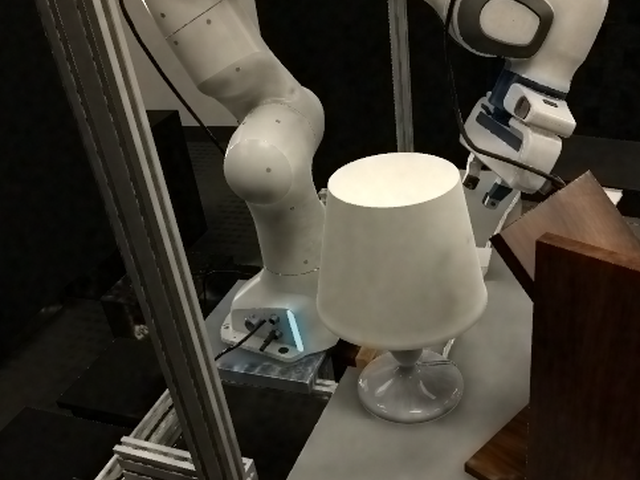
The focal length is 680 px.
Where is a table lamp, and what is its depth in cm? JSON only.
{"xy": [387, 235], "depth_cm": 65.5}
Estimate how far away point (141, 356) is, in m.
2.121
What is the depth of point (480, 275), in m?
0.730
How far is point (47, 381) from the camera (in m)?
2.412
